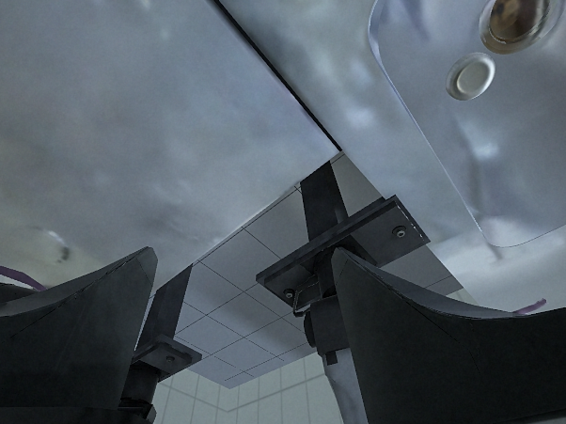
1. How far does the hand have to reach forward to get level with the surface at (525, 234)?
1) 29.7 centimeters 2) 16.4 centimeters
2
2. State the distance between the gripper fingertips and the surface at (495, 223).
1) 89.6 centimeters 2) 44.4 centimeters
2
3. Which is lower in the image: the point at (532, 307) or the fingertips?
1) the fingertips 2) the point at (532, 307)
2
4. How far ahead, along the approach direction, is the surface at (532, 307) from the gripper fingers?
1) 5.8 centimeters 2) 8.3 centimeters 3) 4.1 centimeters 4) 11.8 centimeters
3
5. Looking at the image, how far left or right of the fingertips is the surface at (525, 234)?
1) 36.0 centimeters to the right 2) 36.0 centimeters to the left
1
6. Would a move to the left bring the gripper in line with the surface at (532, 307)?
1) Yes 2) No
2
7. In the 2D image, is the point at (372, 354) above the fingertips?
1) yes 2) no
2
